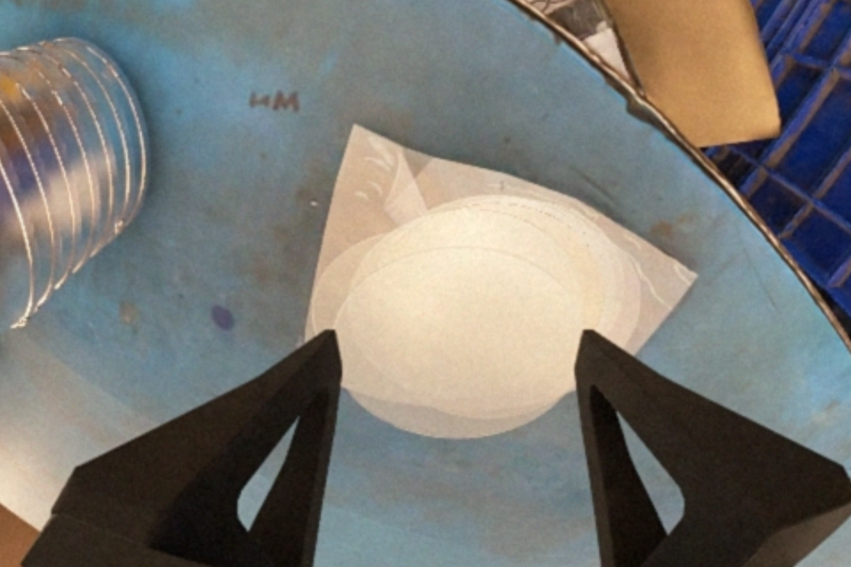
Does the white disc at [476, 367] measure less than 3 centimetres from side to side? Nope
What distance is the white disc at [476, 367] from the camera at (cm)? 11.7 centimetres
